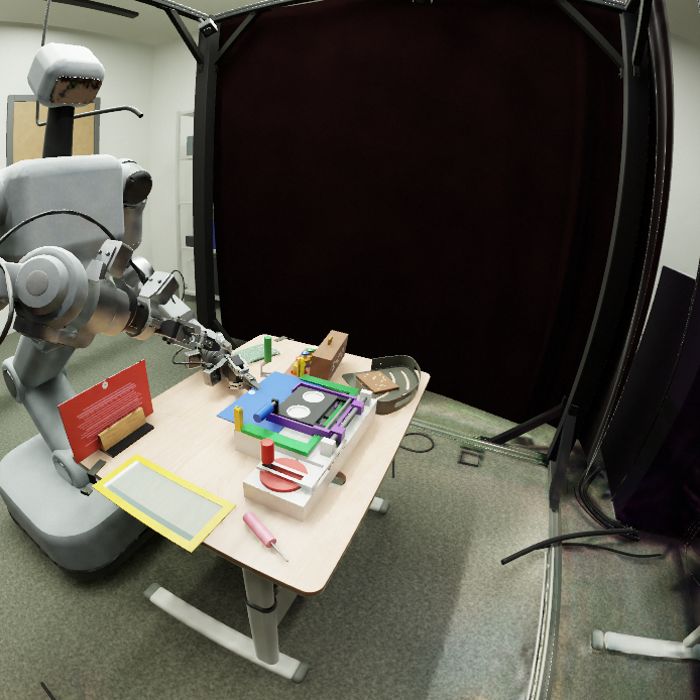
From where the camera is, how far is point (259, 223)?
1991mm

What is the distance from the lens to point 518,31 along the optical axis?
1114mm

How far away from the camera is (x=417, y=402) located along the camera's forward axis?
1.000 meters

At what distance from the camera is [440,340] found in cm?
185.9

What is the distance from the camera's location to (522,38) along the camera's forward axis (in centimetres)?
112.4

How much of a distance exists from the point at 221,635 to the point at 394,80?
2.118 m

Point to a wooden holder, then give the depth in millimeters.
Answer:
(124, 431), 723 millimeters

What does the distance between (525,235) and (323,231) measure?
3.179ft

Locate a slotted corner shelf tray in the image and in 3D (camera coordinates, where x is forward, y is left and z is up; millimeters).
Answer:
(384,409), at (926, -84, -141)

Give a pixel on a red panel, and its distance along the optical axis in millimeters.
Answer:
[81, 410], 617 millimeters

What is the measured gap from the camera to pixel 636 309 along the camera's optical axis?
48.54 inches

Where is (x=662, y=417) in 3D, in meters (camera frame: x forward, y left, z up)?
(1.178, -1.239, -0.250)

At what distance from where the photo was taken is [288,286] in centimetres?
209.8

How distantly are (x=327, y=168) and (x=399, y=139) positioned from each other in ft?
1.299

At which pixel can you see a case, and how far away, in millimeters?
(335,345), 1059 millimeters

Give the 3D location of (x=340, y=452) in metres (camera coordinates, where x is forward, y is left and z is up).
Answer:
(0.711, 0.016, -0.191)

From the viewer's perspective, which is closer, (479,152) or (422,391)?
(422,391)

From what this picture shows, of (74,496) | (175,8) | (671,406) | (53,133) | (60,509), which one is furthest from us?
(175,8)

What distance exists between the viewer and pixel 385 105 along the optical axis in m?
1.493

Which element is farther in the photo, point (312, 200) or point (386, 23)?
point (312, 200)

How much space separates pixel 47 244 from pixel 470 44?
1.685 m

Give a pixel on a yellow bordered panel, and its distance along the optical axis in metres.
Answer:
(155, 501), 0.587 metres

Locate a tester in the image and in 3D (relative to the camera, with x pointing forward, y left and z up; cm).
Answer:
(289, 467), at (65.7, 10.4, -20.7)
